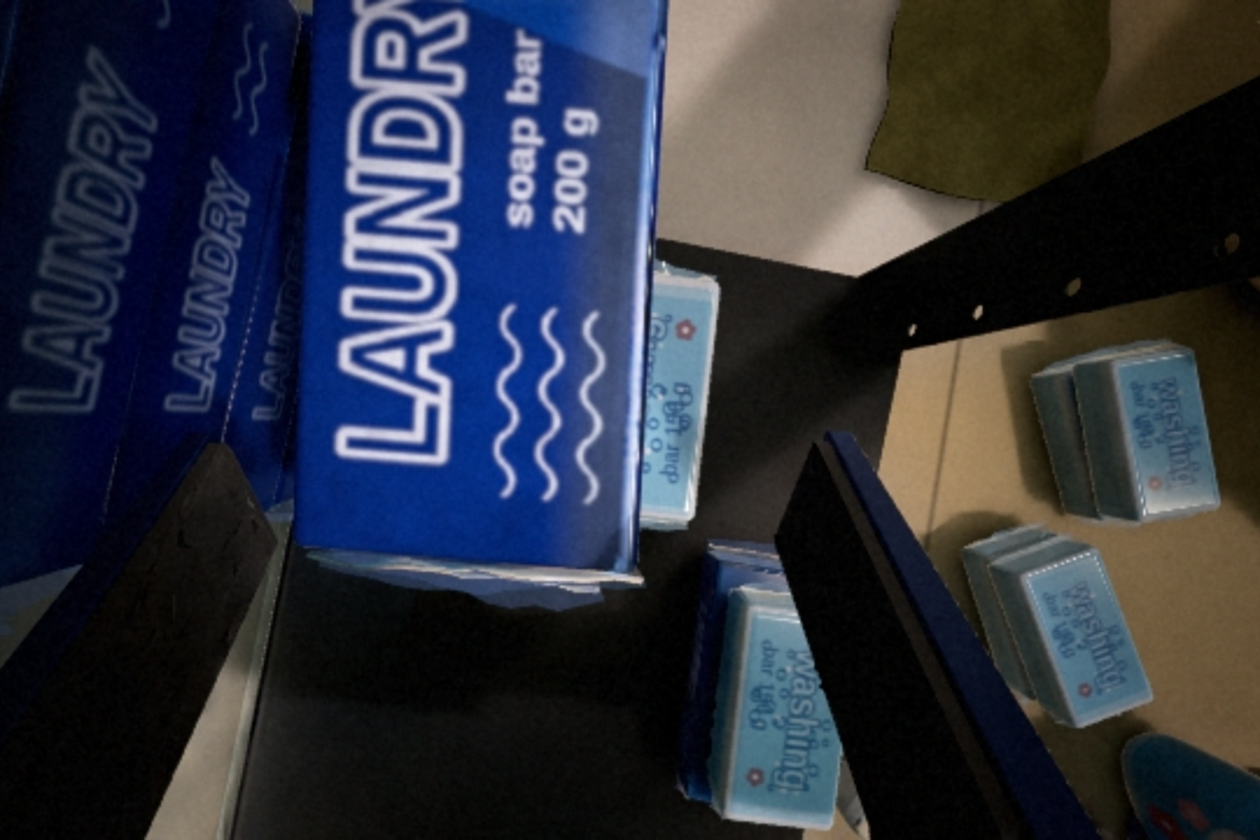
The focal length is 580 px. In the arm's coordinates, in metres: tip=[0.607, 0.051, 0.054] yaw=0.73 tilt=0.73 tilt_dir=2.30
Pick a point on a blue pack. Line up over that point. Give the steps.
Blue pack: at (414, 159)
Where the gripper would land: (525, 489)
Gap right in the picture ≈ -0.019 m
Gap up in the picture ≈ 0.058 m
Picture right, in the arm's axes = (cos(yaw), sin(yaw)) = (cos(0.73), sin(0.73)) = (0.745, 0.667)
Picture up, in the arm's axes = (-sin(yaw), cos(yaw)) = (-0.667, 0.745)
Move = gap right × picture right + gap up × picture up = -0.019 × (0.745, 0.667) + 0.058 × (-0.667, 0.745) = (-0.053, 0.031) m
New position = tip + move = (0.607, 0.051) + (-0.053, 0.031) = (0.554, 0.082) m
Length of the move = √((-0.053)² + 0.031²) = 0.061 m
Lined up before the move (within 0.02 m)? 0.061 ≥ 0.02, so no
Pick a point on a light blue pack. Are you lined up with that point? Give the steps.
Light blue pack: at (1153, 393)
Where the gripper would land: (525, 489)
Gap right in the picture ≈ 0.347 m
Gap up in the picture ≈ 0.030 m
Picture right, in the arm's axes = (cos(yaw), sin(yaw)) = (cos(0.73), sin(0.73)) = (0.745, 0.667)
Picture up, in the arm's axes = (-sin(yaw), cos(yaw)) = (-0.667, 0.745)
Move = gap right × picture right + gap up × picture up = 0.347 × (0.745, 0.667) + 0.030 × (-0.667, 0.745) = (0.239, 0.254) m
New position = tip + move = (0.607, 0.051) + (0.239, 0.254) = (0.846, 0.305) m
Length of the move = √(0.239² + 0.254²) = 0.349 m
Lined up (within 0.02 m)? 0.349 ≥ 0.02, so no
